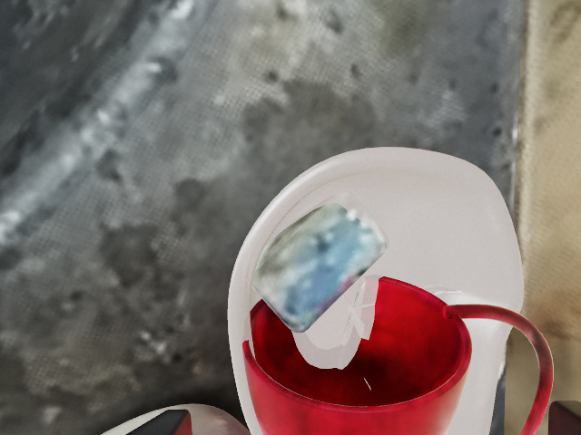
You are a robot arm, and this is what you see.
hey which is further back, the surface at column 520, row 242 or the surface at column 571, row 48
surface at column 520, row 242
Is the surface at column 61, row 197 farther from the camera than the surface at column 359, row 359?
No.
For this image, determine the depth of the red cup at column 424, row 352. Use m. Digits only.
0.155
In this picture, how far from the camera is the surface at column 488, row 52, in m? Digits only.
0.147
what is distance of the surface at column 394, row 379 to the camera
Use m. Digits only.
0.163
